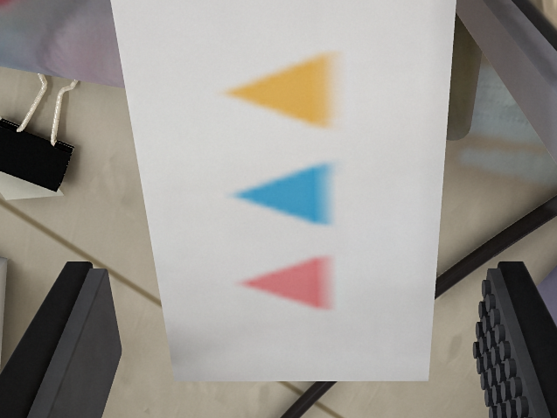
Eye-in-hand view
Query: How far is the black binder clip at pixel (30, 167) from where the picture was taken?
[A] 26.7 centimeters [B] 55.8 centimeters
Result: A
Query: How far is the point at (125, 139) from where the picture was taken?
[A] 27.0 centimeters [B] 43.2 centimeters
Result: A
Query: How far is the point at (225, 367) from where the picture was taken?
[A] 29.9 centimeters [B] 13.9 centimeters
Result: B
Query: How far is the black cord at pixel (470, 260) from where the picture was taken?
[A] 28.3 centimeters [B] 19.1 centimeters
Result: A
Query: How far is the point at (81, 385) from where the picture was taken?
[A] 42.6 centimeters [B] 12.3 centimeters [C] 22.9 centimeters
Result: B
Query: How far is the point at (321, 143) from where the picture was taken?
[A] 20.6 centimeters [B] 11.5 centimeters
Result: B
